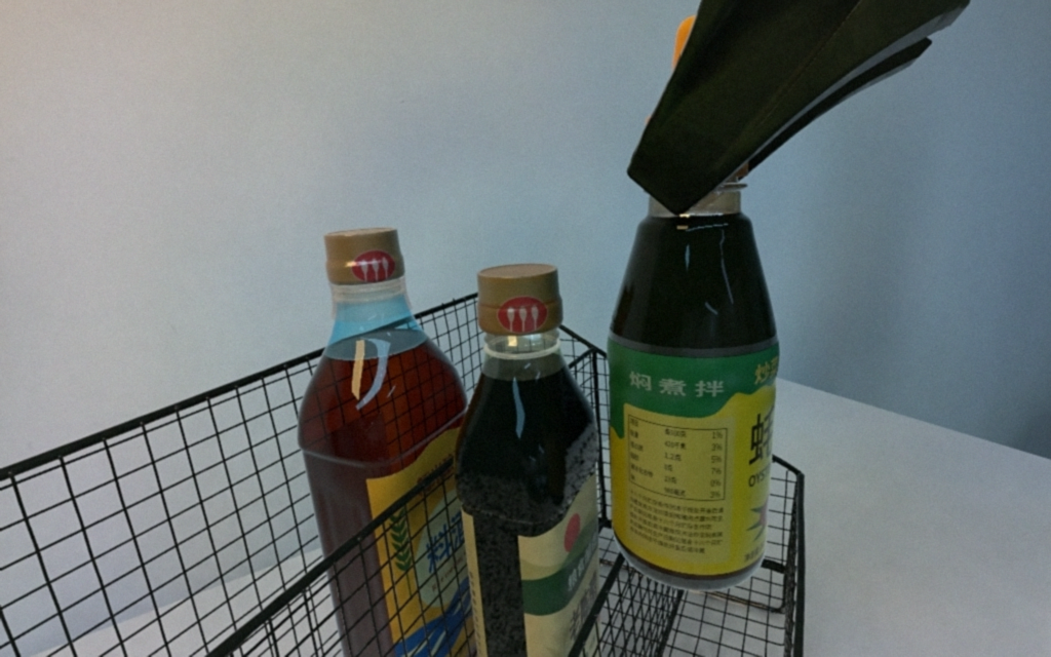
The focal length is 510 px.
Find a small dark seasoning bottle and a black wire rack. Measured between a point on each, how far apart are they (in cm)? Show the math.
Small dark seasoning bottle: pixel (666, 484), depth ~ 16.3 cm
Black wire rack: pixel (335, 557), depth ~ 17.9 cm
Offset in the image plane ~ 11.5 cm
Depth offset = 17.9 - 16.3 = 1.6 cm
Straight-line distance = sqrt(offset in the image plane**2 + depth offset**2) = sqrt(11.5**2 + 1.6**2) = 11.6 cm
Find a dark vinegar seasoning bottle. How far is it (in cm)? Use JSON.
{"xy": [538, 497], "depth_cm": 18.9}
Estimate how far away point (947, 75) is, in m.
0.90
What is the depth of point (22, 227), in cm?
33.9
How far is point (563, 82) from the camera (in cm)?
52.2
